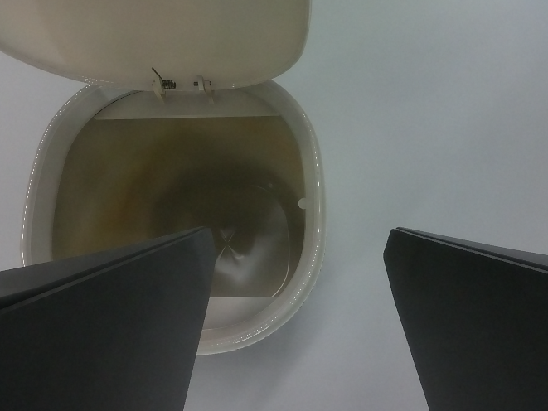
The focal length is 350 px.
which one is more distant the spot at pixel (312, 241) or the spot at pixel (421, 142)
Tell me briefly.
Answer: The spot at pixel (421, 142), I'd say.
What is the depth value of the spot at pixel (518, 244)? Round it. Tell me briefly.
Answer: Roughly 0.28 m.
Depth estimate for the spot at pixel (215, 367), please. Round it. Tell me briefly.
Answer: About 0.26 m.
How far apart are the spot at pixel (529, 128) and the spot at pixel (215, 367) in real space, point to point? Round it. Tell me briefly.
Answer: Approximately 0.33 m.
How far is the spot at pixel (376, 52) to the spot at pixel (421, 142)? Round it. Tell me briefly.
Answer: Estimated: 0.10 m.
